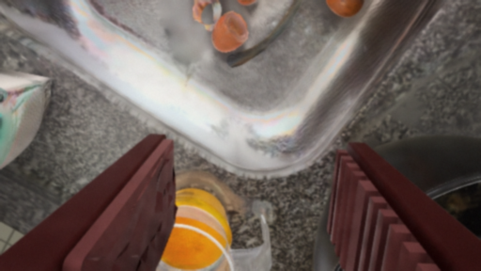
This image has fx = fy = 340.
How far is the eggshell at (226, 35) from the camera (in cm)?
45.9
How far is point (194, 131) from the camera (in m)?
0.383
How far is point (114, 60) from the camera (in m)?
0.397
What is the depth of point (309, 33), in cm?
45.6
